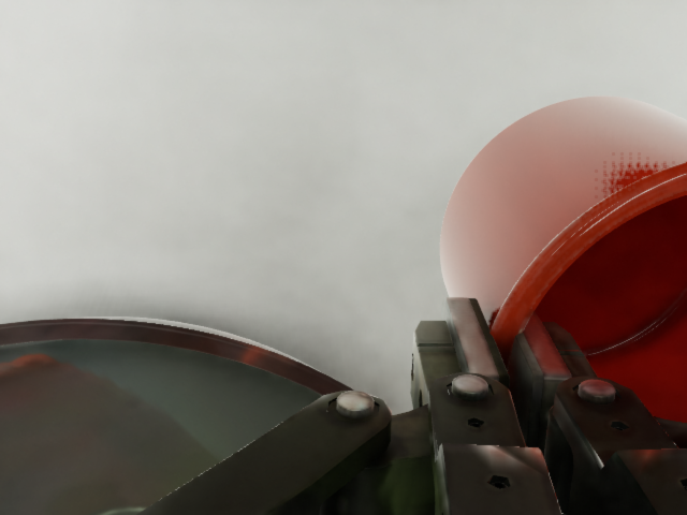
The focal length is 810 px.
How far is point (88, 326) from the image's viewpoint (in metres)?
0.257

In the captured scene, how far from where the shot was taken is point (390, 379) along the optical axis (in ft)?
1.111

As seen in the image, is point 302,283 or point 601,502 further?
point 302,283

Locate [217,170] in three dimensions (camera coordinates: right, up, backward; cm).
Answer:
(-4.6, 3.2, -29.8)

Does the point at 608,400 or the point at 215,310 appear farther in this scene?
the point at 215,310

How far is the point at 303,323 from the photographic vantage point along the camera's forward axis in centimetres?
32.6

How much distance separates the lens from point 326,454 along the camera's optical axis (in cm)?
10.6

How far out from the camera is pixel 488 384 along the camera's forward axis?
0.123m

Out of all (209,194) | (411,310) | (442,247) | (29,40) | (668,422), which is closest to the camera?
(668,422)

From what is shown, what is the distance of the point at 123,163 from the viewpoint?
0.295 m

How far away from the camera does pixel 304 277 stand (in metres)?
0.317

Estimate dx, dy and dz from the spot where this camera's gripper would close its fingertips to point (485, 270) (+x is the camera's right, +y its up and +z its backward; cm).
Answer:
(0.1, 1.5, -0.2)

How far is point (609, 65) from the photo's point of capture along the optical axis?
0.290m

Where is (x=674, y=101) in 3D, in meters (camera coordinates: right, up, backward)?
(0.121, 0.057, -0.296)

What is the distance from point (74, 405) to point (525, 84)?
0.219 metres

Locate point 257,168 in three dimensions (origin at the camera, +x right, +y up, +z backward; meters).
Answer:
(-0.032, 0.033, -0.298)

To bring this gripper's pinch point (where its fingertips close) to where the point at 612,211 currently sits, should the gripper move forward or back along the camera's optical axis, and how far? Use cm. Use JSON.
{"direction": "back", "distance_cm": 3.3}

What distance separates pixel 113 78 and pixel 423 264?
13.4cm

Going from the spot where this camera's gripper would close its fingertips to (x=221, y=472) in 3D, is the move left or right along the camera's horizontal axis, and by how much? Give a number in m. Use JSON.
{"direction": "left", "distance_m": 0.044}

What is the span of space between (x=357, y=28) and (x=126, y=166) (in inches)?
3.84

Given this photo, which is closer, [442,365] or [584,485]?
[584,485]

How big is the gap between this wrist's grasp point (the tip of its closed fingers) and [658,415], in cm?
7.1

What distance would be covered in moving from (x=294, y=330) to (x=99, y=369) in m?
0.080

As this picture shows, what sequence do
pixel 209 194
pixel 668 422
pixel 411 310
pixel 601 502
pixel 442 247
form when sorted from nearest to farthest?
1. pixel 601 502
2. pixel 668 422
3. pixel 442 247
4. pixel 209 194
5. pixel 411 310

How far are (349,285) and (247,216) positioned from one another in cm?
4.9

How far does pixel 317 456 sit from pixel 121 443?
10.14 inches

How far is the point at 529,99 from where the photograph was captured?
0.293 m
